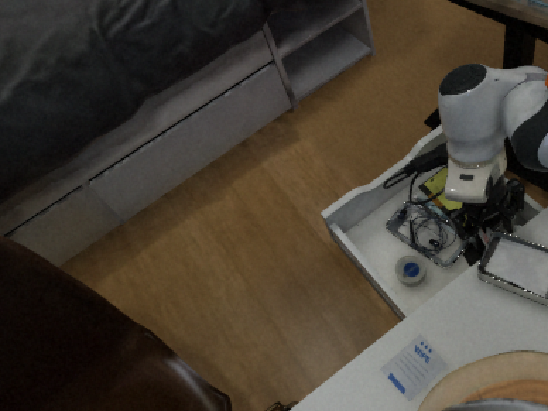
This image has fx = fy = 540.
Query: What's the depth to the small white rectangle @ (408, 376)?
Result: Somewhere near 2.6 ft.
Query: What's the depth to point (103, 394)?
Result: Somewhere near 4.1 ft.
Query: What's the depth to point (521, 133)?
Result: Somewhere near 2.2 ft.
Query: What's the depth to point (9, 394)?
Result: Somewhere near 3.9 ft.
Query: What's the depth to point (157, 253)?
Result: Somewhere near 6.5 ft.
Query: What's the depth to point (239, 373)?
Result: Somewhere near 5.4 ft.
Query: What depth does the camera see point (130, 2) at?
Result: It's roughly 5.0 ft from the lens.
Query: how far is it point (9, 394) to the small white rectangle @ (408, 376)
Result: I'd say 2.8 ft.
